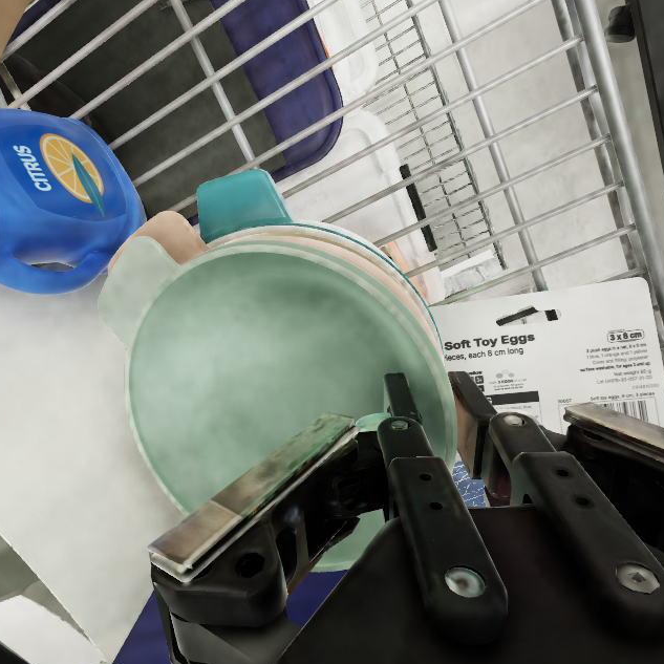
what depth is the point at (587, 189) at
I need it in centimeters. Roughly 86.2cm.
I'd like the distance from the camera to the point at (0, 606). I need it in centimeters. 14.4cm.
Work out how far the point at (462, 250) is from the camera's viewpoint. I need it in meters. The camera is 0.222m from the point at (462, 250).
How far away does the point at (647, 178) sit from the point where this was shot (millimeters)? Looks like 842mm.
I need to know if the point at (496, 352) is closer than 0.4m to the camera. yes
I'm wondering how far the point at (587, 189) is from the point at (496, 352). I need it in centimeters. Estimated: 79.7cm.
